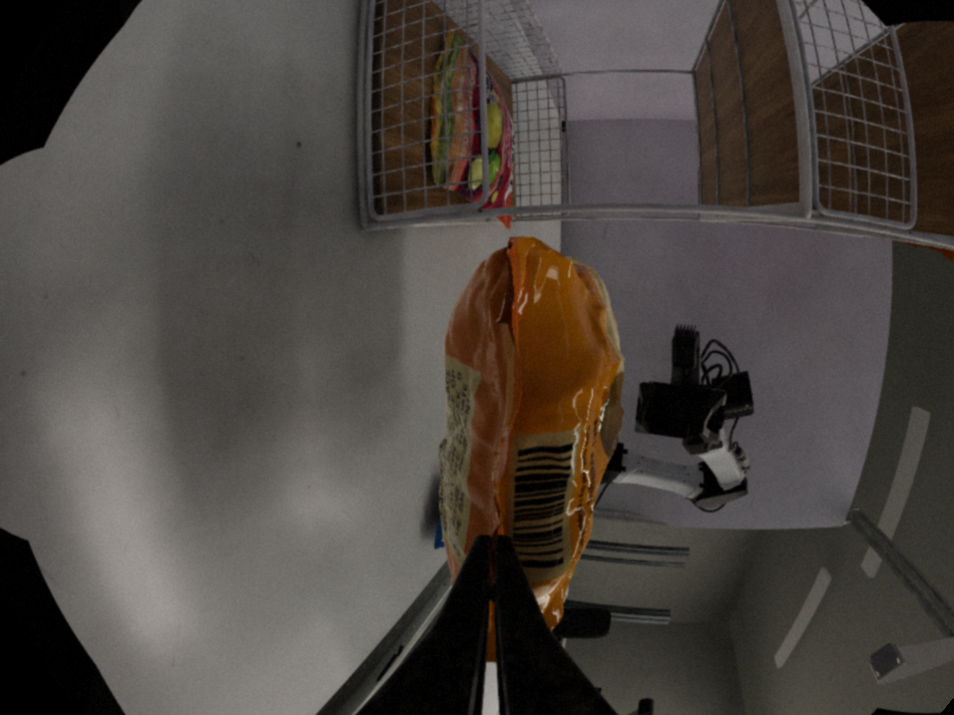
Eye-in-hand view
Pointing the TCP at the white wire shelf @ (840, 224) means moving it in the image up.
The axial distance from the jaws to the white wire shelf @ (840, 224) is 8.7 centimetres.
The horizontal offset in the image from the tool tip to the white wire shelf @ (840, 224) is 16.9 centimetres right.
